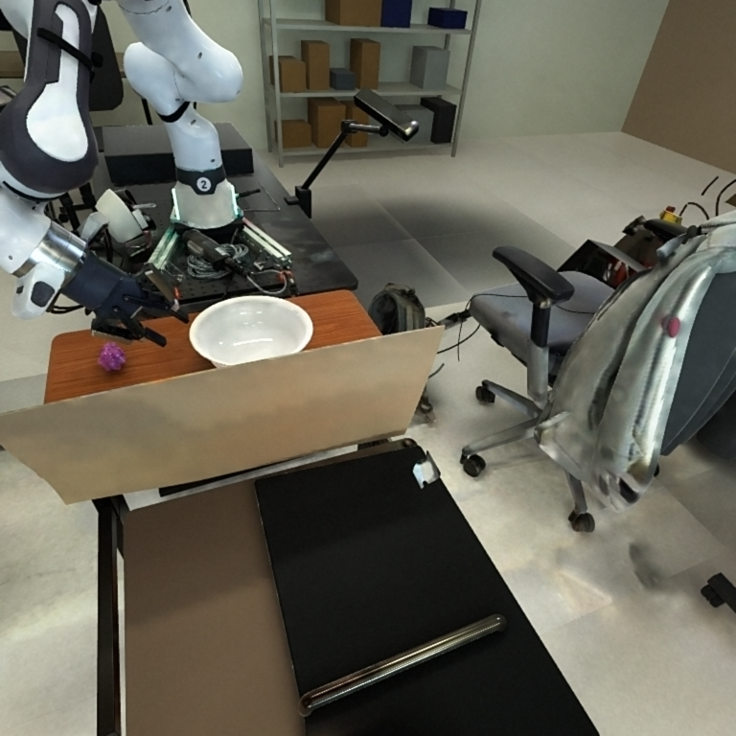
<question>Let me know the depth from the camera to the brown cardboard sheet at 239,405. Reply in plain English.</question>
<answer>In this image, the depth of the brown cardboard sheet at 239,405 is roughly 0.686 metres.</answer>
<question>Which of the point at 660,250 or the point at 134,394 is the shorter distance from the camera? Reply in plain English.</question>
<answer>The point at 660,250 and the point at 134,394 differ in depth, and the closer of them is the point at 134,394.</answer>
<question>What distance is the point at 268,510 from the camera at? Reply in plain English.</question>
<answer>The camera sees the point at 268,510 at a depth of 0.762 metres.</answer>
